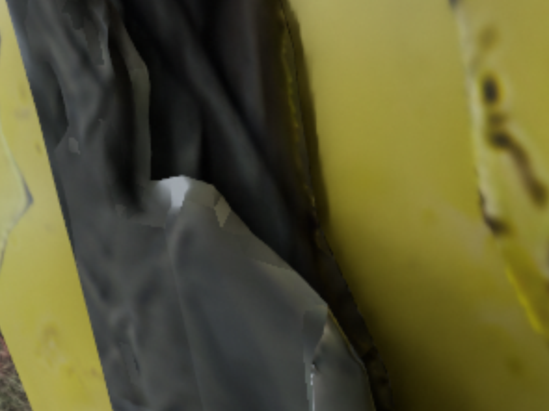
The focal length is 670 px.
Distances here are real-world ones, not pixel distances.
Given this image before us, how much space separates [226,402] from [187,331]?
0.055ft

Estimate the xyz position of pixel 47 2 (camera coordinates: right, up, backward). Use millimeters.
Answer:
(-47, 42, -148)

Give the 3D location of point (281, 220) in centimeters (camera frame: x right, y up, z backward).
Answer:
(0.2, -0.3, -12.6)

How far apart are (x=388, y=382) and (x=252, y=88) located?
0.059m

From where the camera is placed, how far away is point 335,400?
0.292 feet

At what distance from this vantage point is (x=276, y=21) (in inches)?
4.73

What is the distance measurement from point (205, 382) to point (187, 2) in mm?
72

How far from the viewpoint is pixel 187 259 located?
0.421 ft

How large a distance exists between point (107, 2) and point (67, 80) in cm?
2.1

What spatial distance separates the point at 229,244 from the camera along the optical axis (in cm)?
11.4

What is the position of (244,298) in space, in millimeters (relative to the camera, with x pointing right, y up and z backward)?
(-5, -16, -114)

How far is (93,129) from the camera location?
0.478 ft

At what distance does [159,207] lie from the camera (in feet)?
0.454

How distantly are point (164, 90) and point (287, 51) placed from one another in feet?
0.097

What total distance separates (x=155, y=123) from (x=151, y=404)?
6.3 cm

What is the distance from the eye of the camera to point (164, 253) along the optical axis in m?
0.135

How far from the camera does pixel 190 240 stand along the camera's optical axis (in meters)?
0.125

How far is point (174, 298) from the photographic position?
0.136m
